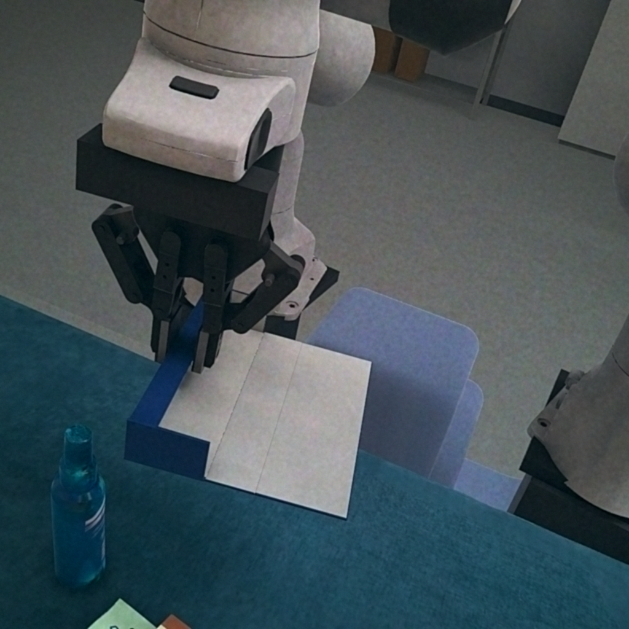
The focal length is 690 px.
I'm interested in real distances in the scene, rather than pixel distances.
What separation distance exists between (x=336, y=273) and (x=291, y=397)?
1.707ft

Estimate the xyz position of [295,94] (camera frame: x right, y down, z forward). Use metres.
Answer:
(-0.009, -0.110, 0.346)

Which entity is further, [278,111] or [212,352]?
[212,352]

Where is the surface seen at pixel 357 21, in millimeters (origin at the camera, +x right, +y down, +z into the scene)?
(40, -277, 656)

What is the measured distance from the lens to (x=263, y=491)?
0.416m

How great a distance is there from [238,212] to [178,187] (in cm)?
2.9

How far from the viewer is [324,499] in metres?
0.421

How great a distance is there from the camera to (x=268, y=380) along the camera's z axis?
0.499 metres

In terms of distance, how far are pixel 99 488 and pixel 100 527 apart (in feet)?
0.134

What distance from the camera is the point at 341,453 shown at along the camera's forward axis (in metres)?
0.455

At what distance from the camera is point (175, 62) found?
320mm

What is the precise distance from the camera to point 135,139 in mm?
297

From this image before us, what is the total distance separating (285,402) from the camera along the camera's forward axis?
484 millimetres

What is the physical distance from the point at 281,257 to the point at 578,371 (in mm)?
518

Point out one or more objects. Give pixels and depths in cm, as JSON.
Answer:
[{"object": "open box", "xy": [275, 438], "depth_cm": 45.3}, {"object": "blue bottle", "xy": [84, 513], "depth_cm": 49.1}]

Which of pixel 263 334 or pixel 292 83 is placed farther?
pixel 263 334

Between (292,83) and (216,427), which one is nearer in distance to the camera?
(292,83)

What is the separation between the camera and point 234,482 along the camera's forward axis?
1.367 feet
